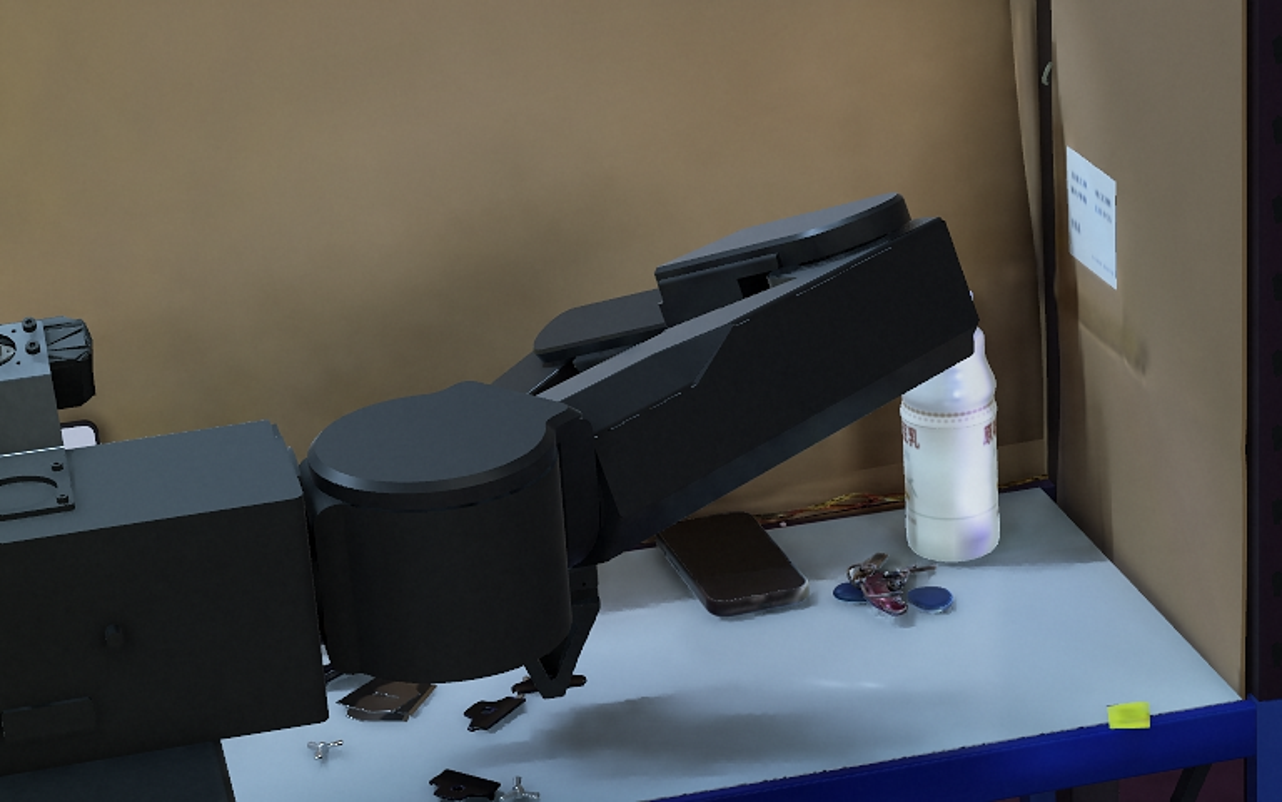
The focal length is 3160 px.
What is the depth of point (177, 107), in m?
2.182
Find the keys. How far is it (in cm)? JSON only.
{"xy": [887, 600], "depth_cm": 220.7}
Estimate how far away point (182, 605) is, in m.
1.468
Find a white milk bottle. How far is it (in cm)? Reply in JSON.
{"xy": [945, 428], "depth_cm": 223.8}
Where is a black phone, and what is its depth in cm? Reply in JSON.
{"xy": [726, 545], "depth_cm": 230.7}
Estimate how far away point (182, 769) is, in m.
1.470
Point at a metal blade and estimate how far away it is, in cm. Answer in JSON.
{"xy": [396, 690], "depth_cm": 214.1}
